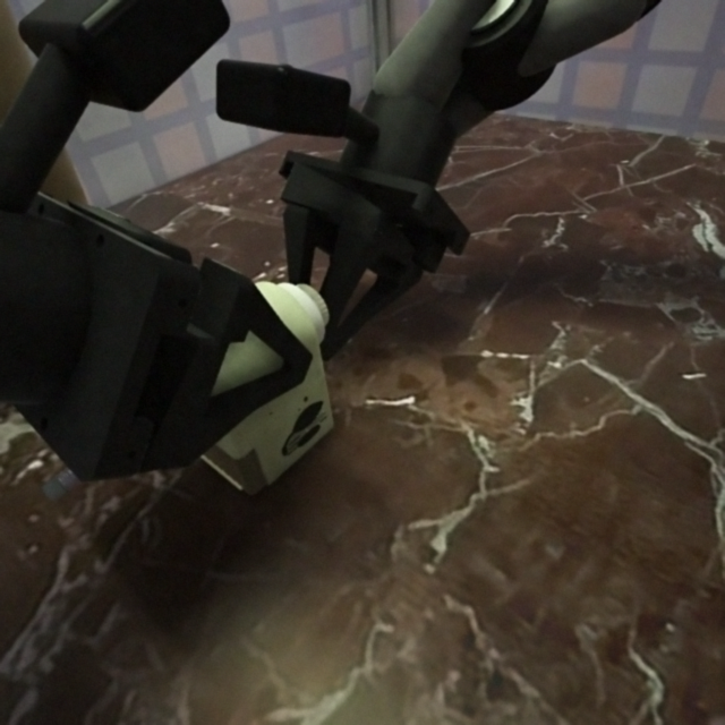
* **lens-to-spot at (x=377, y=560) distance:** 21 centimetres
* **nearest to cam (the spot at (x=528, y=104)|the spot at (x=394, y=527)):** the spot at (x=394, y=527)
* **the spot at (x=574, y=80) distance from viewpoint:** 65 centimetres
* **depth of the spot at (x=429, y=521):** 22 centimetres
